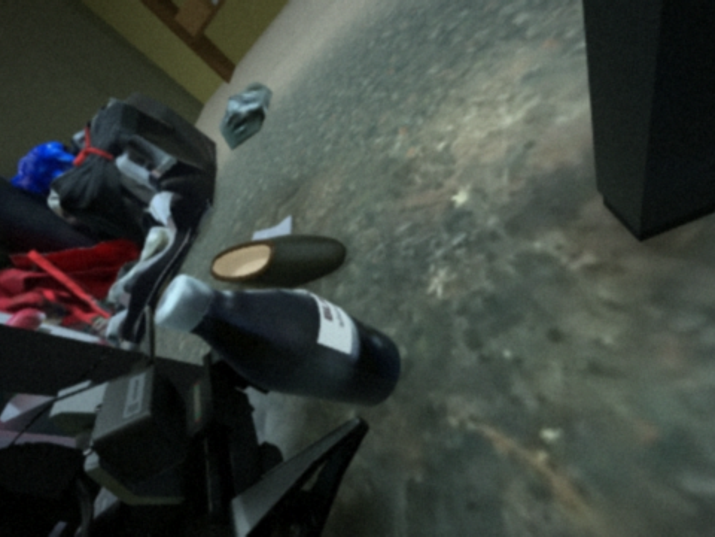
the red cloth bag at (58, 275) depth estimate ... 77.7 centimeters.
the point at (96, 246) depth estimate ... 85.6 centimeters.
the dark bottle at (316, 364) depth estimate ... 17.8 centimeters.
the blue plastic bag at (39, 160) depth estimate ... 77.4 centimeters.
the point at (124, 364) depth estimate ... 30.1 centimeters.
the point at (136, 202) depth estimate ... 82.3 centimeters.
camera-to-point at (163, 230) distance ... 78.9 centimeters.
